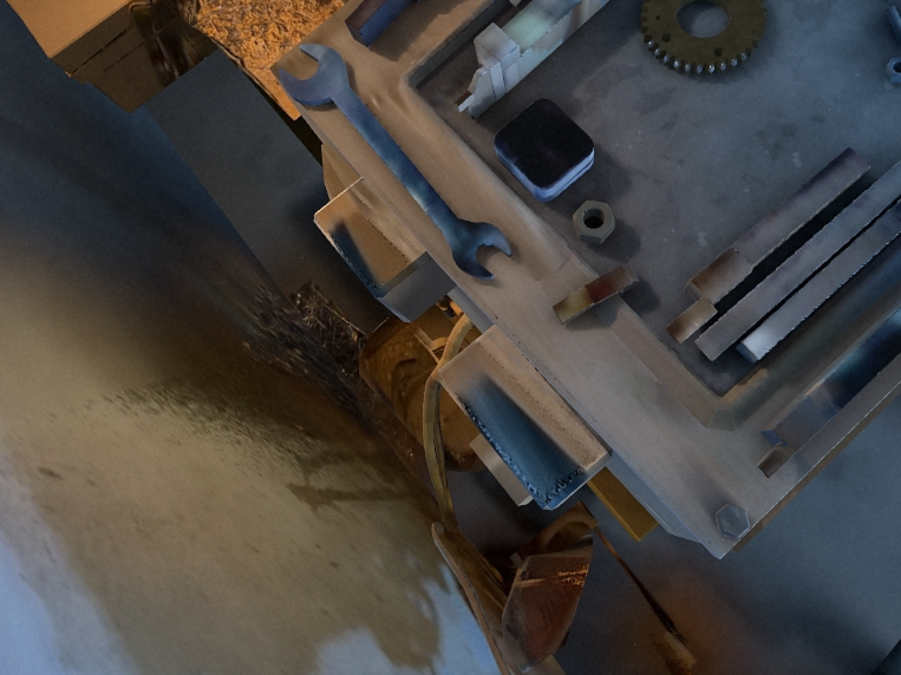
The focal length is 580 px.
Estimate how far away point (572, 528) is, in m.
1.203
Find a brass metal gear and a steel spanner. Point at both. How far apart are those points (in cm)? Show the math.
Brass metal gear: at (746, 39), depth ≈ 35.8 cm
Steel spanner: at (467, 233), depth ≈ 34.8 cm
Difference in the image plane ≈ 21.2 cm
Depth difference = 35.8 - 34.8 = 1.0 cm
Total distance = sqrt(difference in the image plane^2 + depth difference^2) = sqrt(21.2^2 + 1.0^2) = 21.2 cm
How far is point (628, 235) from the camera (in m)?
0.346
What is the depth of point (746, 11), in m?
0.363
